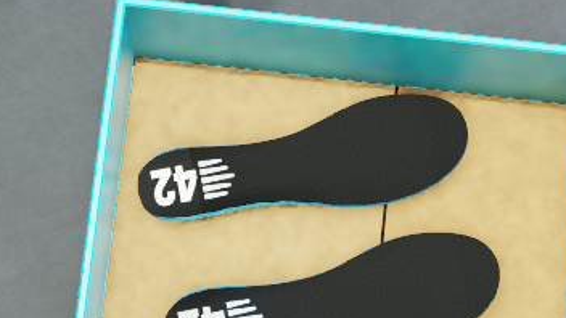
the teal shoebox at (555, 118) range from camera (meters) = 1.62
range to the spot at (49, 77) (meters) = 1.62
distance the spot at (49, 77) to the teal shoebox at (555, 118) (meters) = 0.40
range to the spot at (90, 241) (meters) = 1.45
